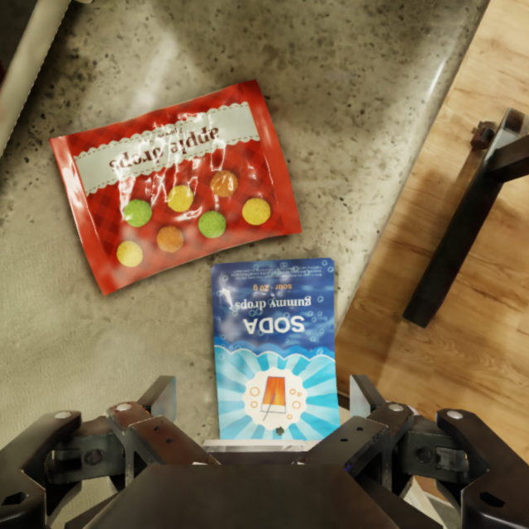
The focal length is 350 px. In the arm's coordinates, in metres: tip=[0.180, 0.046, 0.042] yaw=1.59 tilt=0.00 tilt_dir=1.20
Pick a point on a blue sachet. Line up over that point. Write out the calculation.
Blue sachet: at (256, 350)
Going straight down, the gripper lands at: (265, 359)
Gap right in the picture ≈ -0.006 m
Gap up in the picture ≈ 0.005 m
Picture right, in the arm's axes = (cos(yaw), sin(yaw)) = (cos(1.59), sin(1.59)) = (-0.019, 1.000)
Picture up, in the arm's axes = (-sin(yaw), cos(yaw)) = (-1.000, -0.019)
Move = gap right × picture right + gap up × picture up = -0.006 × (-0.019, 1.000) + 0.005 × (-1.000, -0.019) = (-0.005, -0.006) m
New position = tip + move = (0.180, 0.046) + (-0.005, -0.006) = (0.175, 0.040) m
Distance to move = √((-0.005)² + (-0.006)²) = 0.008 m
Lined up already (within 0.02 m)? 0.008 < 0.02, so yes
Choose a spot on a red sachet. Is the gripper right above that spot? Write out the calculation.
Red sachet: at (199, 187)
Going straight down, the gripper lands at: (265, 359)
Gap right in the picture ≈ -0.040 m
Gap up in the picture ≈ 0.109 m
Picture right, in the arm's axes = (cos(yaw), sin(yaw)) = (cos(1.59), sin(1.59)) = (-0.019, 1.000)
Picture up, in the arm's axes = (-sin(yaw), cos(yaw)) = (-1.000, -0.019)
Move = gap right × picture right + gap up × picture up = -0.040 × (-0.019, 1.000) + 0.109 × (-1.000, -0.019) = (-0.108, -0.042) m
New position = tip + move = (0.180, 0.046) + (-0.108, -0.042) = (0.072, 0.004) m
Distance to move = √((-0.108)² + (-0.042)²) = 0.116 m
Lined up (within 0.02 m)? 0.116 ≥ 0.02, so no
